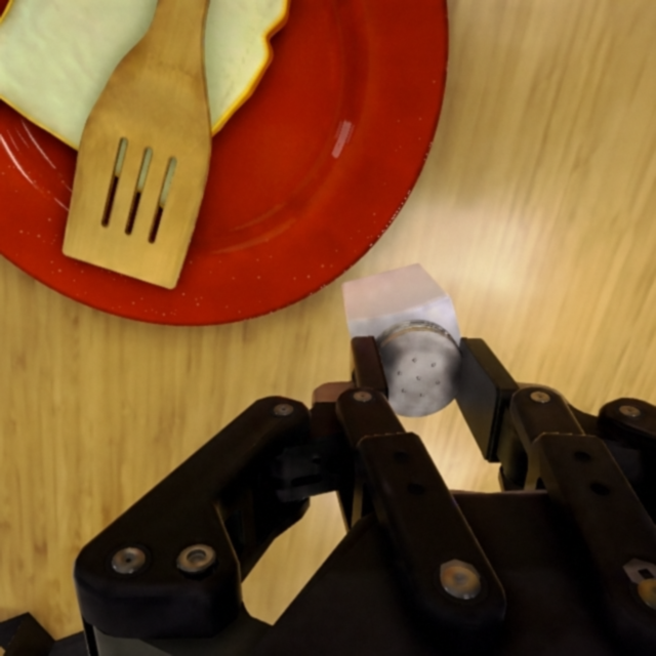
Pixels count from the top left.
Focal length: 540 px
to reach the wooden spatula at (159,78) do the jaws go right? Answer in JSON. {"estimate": false}
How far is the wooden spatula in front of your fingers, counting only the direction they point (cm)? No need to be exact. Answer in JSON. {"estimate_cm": 11}
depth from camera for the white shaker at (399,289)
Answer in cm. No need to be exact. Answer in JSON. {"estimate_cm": 19}
